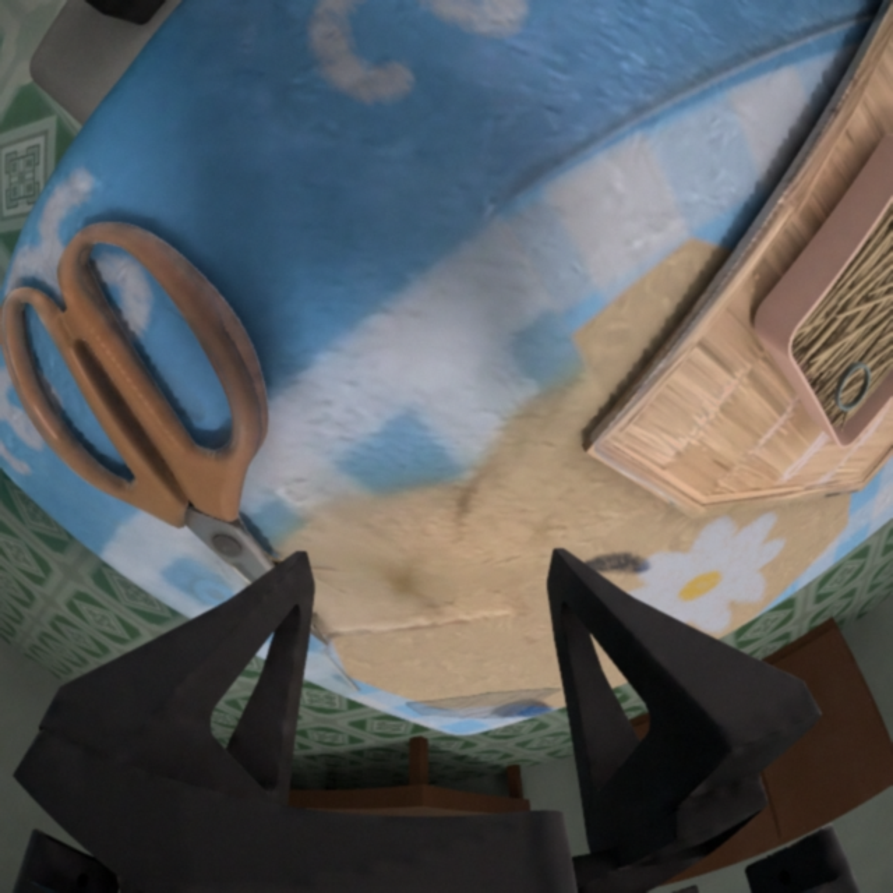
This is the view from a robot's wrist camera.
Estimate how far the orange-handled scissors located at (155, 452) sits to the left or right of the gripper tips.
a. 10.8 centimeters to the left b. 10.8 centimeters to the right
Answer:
a.
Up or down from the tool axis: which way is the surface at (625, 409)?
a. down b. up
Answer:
b.
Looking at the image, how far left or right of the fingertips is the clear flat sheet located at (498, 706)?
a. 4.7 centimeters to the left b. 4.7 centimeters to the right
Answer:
b.
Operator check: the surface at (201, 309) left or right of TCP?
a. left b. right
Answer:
a.
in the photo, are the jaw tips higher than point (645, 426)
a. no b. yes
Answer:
a.
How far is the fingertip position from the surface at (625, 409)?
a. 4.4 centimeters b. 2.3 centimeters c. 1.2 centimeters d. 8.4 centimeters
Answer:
d.
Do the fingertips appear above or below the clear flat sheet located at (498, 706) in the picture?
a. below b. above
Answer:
b.
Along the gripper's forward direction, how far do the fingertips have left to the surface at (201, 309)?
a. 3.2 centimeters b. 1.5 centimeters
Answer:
a.
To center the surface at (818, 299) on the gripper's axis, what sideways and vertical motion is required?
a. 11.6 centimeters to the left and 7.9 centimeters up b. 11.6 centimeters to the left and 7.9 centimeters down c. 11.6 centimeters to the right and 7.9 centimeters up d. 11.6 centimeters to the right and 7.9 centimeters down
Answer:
c.
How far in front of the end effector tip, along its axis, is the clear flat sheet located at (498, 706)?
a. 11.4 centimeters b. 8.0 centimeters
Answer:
b.
